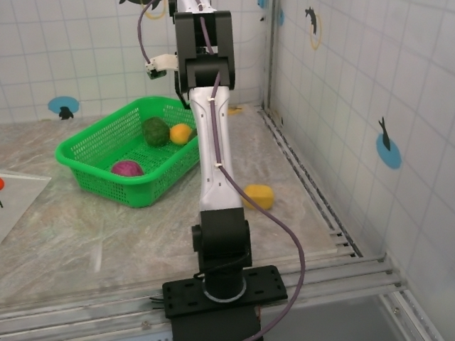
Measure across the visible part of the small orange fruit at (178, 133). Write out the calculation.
Actual size: about 5.6 cm
Opposite edges: (175, 143), (183, 123)
Size in pixels = sqrt((183 - 175)^2 + (143 - 123)^2) = 22 px
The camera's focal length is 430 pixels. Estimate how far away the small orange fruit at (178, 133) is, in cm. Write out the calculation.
Distance from the camera = focal length * actual size / size in pixels = 430 * 5.6 / 22 = 109.5 cm
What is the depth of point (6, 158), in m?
1.098
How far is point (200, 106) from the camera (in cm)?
67.5
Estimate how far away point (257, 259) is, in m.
0.798
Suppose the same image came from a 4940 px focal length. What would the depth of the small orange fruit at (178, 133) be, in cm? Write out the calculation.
Distance from the camera = focal length * actual size / size in pixels = 4940 * 5.6 / 22 = 1257.5 cm
